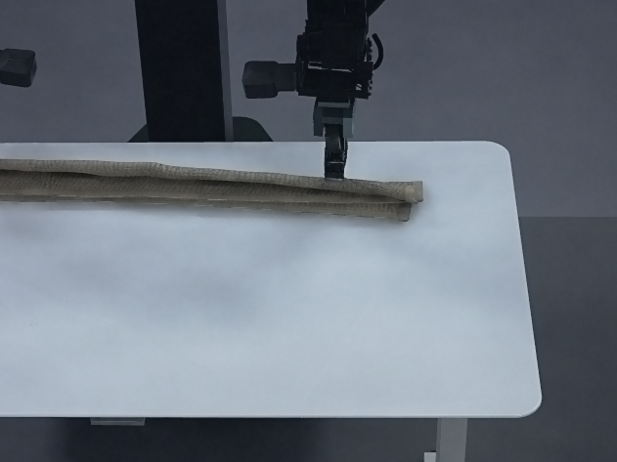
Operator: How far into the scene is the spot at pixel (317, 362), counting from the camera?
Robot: 211 centimetres
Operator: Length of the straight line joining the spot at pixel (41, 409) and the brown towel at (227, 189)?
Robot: 50 centimetres
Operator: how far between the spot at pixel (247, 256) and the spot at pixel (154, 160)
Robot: 28 centimetres
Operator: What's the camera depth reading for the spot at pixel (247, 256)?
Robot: 229 centimetres
